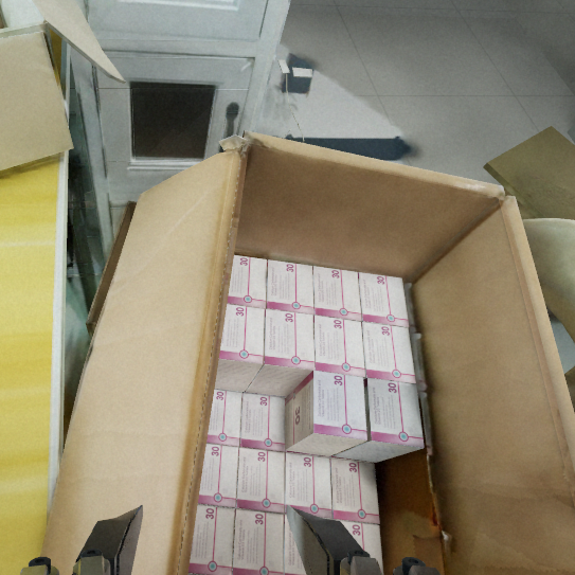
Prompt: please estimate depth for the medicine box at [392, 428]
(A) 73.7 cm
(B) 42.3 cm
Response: (B) 42.3 cm

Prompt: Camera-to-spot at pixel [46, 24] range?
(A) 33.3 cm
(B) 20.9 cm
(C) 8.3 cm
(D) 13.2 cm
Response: (A) 33.3 cm

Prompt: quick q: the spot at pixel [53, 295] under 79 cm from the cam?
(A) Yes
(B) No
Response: (A) Yes

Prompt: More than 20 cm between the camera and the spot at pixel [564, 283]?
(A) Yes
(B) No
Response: (A) Yes

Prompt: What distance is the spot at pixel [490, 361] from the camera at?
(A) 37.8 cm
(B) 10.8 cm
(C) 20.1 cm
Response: (A) 37.8 cm

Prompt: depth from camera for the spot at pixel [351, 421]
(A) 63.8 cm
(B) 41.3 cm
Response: (B) 41.3 cm

